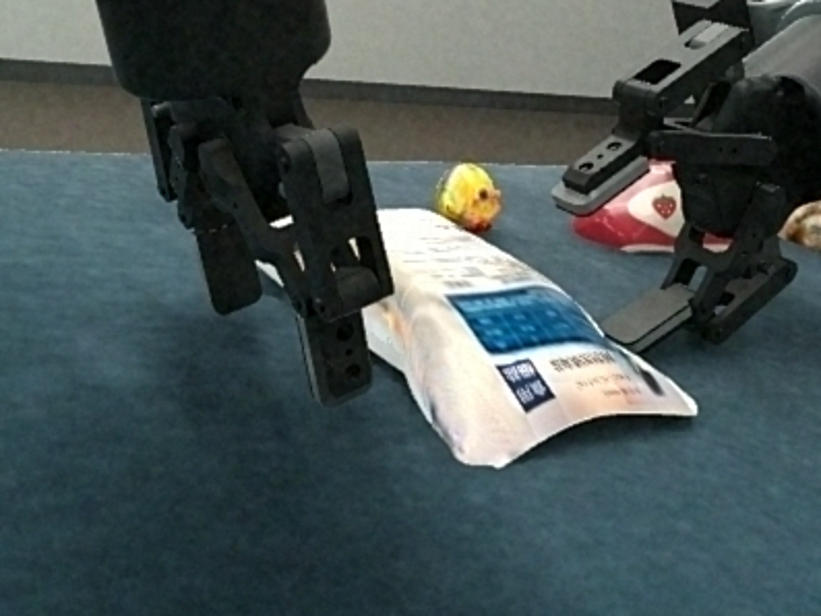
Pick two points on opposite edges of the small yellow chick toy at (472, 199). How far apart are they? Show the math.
Physical size ≈ 3.8 cm
Opposite edges: (438, 182), (498, 212)
Apparent size = √((498 - 438)² + (212 - 182)²) = 67 px
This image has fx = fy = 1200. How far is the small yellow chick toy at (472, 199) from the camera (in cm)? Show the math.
Distance = focal length × physical size / apparent size = 1200 × 3.8 / 67 = 68.1 cm
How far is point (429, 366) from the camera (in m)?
0.440
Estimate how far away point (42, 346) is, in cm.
45.3
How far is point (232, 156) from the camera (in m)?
0.402
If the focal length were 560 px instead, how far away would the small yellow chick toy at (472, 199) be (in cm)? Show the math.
Distance = focal length × physical size / apparent size = 560 × 3.8 / 67 = 31.8 cm
